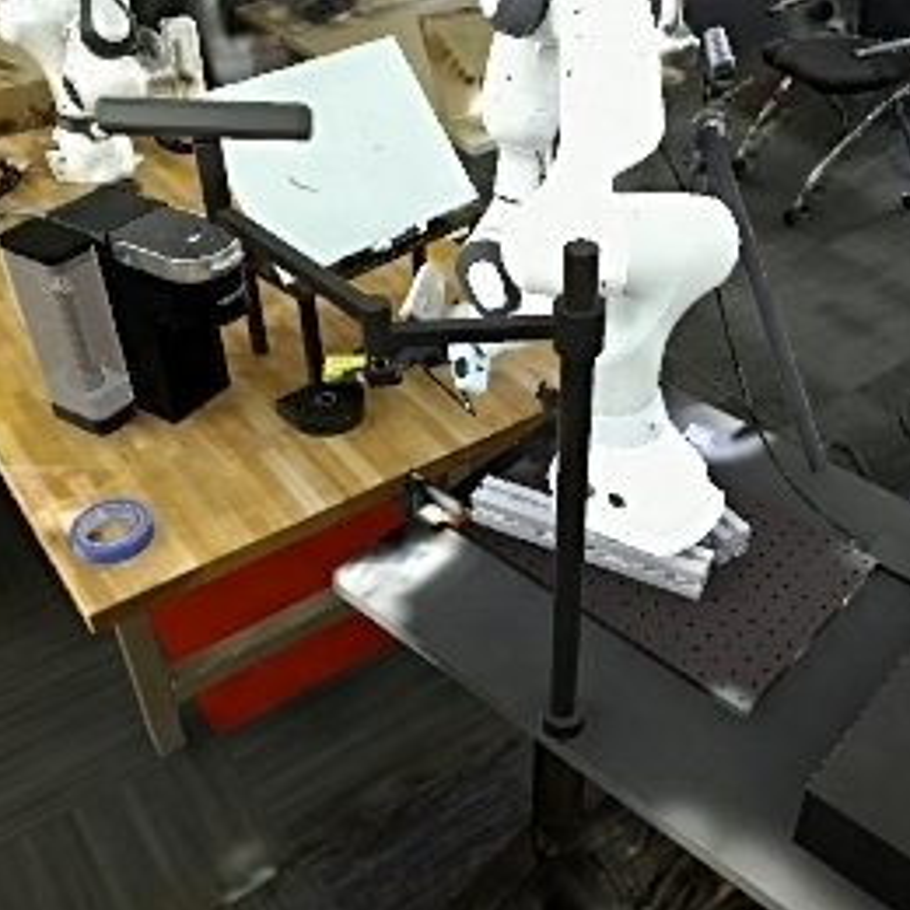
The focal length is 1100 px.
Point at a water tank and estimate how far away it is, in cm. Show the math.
Location: (68, 358)
Endpoints: (31, 340), (111, 318)
Span in the image = √((111 − 31)² + (340 − 318)²) = 83 px
Physical span ≈ 12.5 cm
Depth = focal length × physical span ÷ span in the image = 1100 × 12.5 ÷ 83 = 165.7 cm
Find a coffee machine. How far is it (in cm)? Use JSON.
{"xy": [190, 271], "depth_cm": 147.5}
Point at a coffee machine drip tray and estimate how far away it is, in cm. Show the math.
Location: (309, 404)
Endpoints: (277, 407), (367, 407)
Span in the image = 367 − 277 = 90 px
Physical span ≈ 13.6 cm
Depth = focal length × physical span ÷ span in the image = 1100 × 13.6 ÷ 90 = 166.2 cm
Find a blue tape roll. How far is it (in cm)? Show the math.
Location: (82, 523)
Endpoints: (70, 530), (153, 530)
Span in the image = 153 − 70 = 83 px
Physical span ≈ 10.9 cm
Depth = focal length × physical span ÷ span in the image = 1100 × 10.9 ÷ 83 = 144.5 cm
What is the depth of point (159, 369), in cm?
161.6
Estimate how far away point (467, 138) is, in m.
2.36
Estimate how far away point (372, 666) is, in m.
2.25
